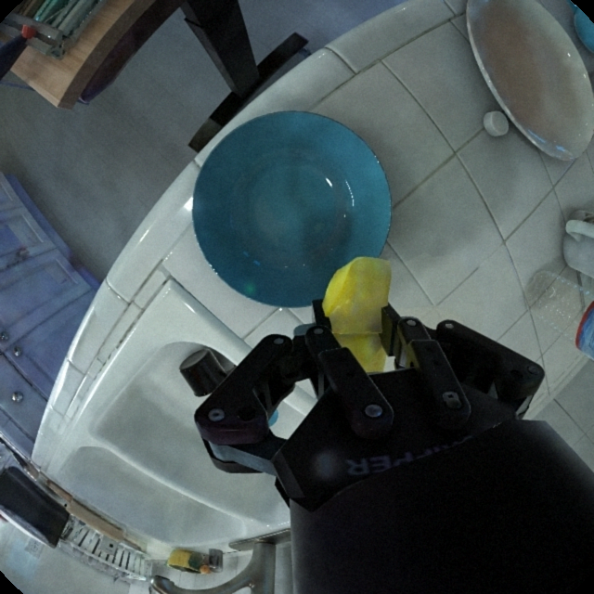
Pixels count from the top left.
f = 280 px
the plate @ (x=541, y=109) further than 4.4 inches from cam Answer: Yes.
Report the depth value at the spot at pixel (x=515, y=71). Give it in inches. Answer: 6.3 inches.
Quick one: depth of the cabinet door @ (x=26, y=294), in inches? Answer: 28.7 inches.
